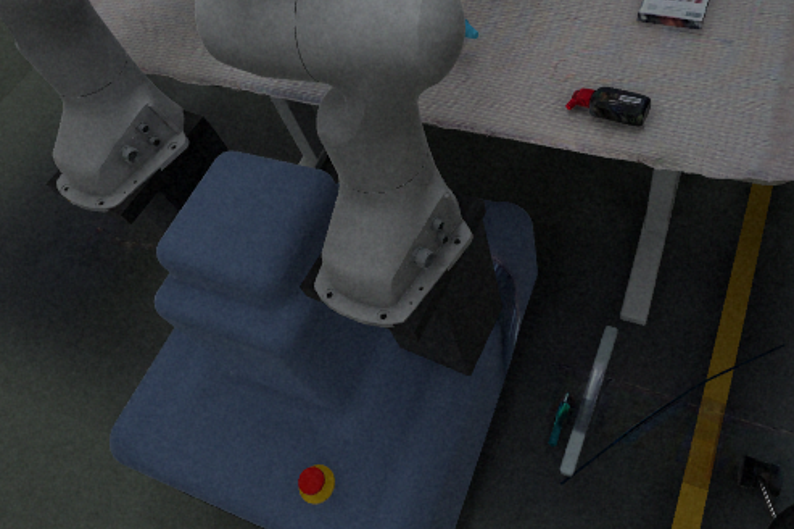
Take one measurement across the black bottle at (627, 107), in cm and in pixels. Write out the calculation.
Actual size ≈ 8.1 cm
Edge pixels: (591, 99), (648, 112)
Apparent size = √((648 − 591)² + (112 − 99)²) = 58 px
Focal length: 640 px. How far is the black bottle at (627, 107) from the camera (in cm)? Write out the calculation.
Depth = focal length × actual size ÷ apparent size = 640 × 8.1 ÷ 58 = 89.4 cm
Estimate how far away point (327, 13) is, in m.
0.52
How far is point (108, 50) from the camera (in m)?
0.88
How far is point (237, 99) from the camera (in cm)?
214.7
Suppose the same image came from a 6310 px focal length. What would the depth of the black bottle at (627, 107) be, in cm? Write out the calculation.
Depth = focal length × actual size ÷ apparent size = 6310 × 8.1 ÷ 58 = 881.2 cm
